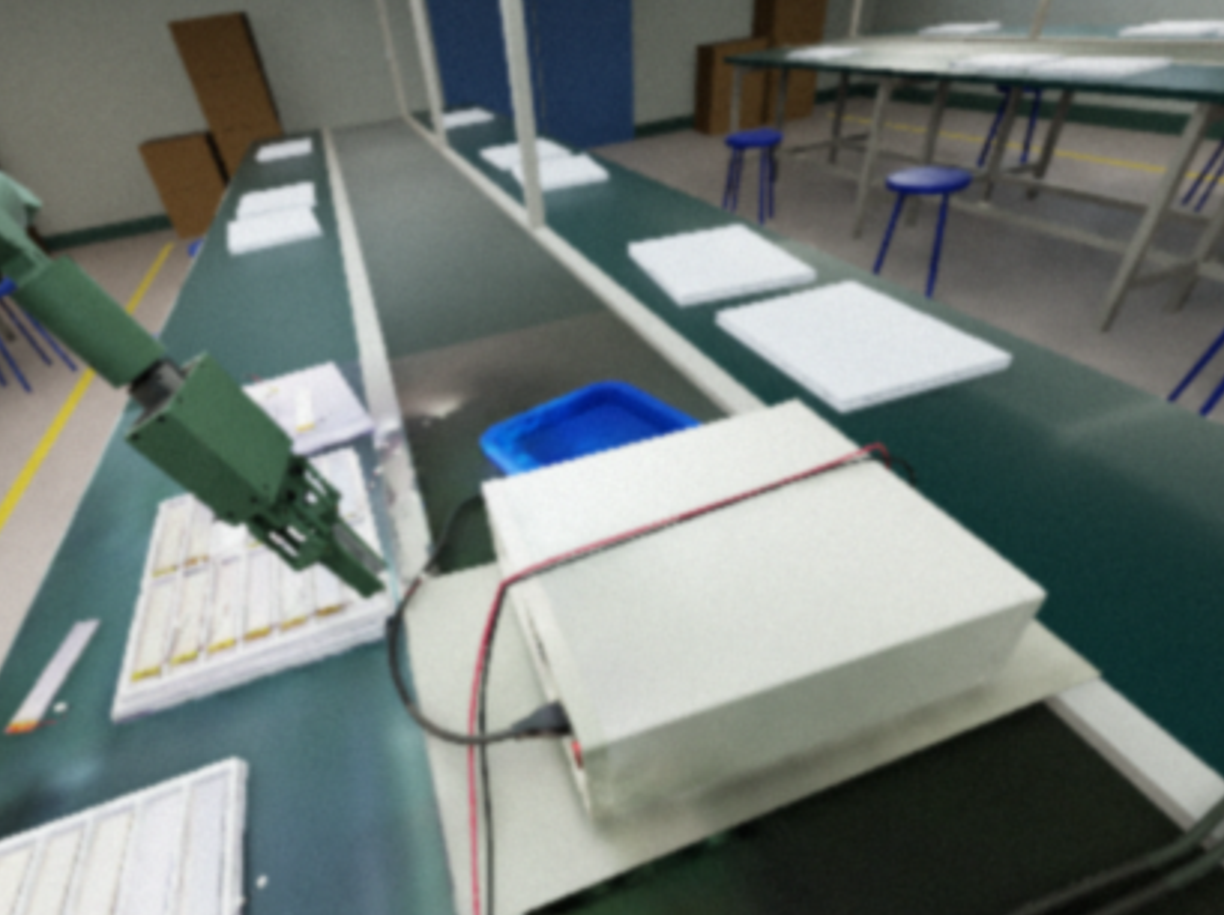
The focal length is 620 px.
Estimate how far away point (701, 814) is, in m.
0.425
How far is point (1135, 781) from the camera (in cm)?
42.3
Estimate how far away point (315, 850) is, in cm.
44.0
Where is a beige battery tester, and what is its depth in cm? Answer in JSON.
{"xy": [863, 566], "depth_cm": 43.7}
